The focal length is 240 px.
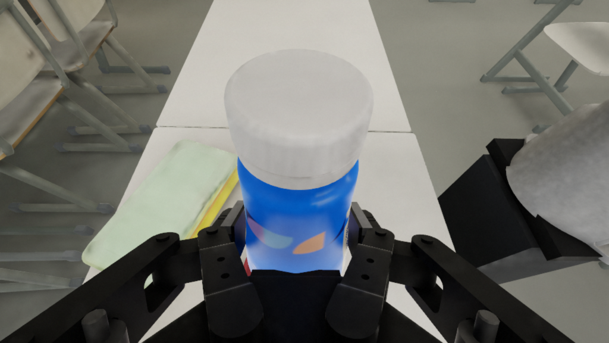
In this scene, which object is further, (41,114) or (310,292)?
(41,114)

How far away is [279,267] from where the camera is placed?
11.4 cm

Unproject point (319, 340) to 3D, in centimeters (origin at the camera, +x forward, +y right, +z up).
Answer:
(5.8, 0.4, -4.0)

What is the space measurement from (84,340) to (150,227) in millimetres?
197

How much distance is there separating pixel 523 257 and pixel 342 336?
0.405 meters

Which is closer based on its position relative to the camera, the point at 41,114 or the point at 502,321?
the point at 502,321

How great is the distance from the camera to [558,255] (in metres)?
0.270

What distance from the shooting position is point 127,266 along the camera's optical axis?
0.083 m

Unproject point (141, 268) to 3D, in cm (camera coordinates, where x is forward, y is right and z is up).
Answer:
(8.3, -5.5, -3.3)

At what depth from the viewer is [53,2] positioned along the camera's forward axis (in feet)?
2.793

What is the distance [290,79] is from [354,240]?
8.9cm

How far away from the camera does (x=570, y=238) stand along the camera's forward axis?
27.8 centimetres

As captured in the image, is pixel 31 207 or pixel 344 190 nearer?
pixel 344 190

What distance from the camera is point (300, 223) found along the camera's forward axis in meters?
0.081

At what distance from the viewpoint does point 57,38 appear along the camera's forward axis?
0.908 m

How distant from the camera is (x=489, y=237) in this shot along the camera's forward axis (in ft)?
1.163

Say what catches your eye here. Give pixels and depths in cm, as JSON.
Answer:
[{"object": "chair", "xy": [62, 25], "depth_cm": 91.2}]

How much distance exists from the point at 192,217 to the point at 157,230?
33mm
